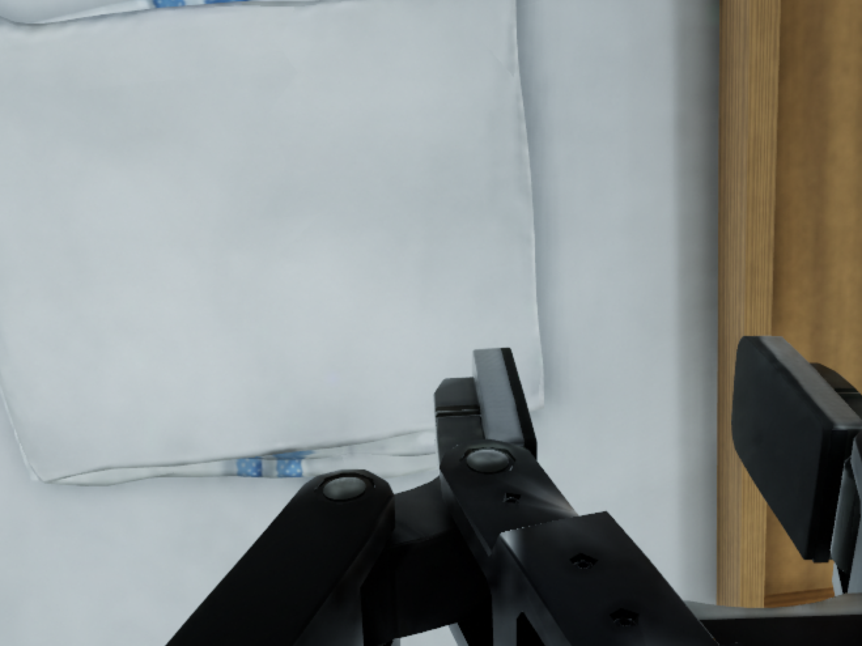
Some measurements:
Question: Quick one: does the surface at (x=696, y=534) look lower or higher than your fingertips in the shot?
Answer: Lower.

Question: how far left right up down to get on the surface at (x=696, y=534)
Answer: Right by 0.067 m, then down by 0.115 m.

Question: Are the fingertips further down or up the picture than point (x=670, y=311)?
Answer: Down.

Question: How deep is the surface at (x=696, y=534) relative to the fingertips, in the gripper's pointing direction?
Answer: 0.131 m.

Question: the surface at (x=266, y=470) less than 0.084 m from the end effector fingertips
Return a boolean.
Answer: False

